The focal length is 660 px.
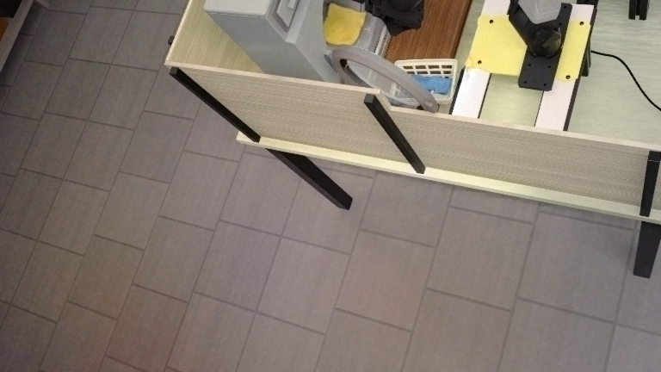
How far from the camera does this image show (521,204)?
2.264 m

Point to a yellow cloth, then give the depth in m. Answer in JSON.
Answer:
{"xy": [349, 21], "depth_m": 1.561}

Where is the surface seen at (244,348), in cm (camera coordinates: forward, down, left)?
(247.7, 61.1, 32.2)

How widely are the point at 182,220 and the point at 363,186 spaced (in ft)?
2.660

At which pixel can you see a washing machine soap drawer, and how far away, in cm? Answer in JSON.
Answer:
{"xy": [285, 8], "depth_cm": 123.3}

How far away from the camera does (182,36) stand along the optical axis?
153.3cm

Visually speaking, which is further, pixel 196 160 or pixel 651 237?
pixel 196 160

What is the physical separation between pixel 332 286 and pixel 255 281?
1.069 feet

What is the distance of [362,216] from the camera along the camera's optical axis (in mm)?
2471

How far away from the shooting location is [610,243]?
211.7cm

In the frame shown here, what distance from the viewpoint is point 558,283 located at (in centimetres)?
213.6

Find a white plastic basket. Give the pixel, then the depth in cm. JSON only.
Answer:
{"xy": [400, 64], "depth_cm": 154.4}

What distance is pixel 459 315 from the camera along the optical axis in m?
2.221

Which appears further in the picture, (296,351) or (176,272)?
(176,272)

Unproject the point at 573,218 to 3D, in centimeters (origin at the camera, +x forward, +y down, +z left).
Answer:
(218.5, 10.7, -80.7)

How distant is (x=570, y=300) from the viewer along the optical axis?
2106 millimetres

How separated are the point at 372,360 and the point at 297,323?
1.052 ft

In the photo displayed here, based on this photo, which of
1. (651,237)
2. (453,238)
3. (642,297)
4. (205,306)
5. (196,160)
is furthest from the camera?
(196,160)

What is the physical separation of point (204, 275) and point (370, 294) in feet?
2.332

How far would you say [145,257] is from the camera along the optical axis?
9.133 feet
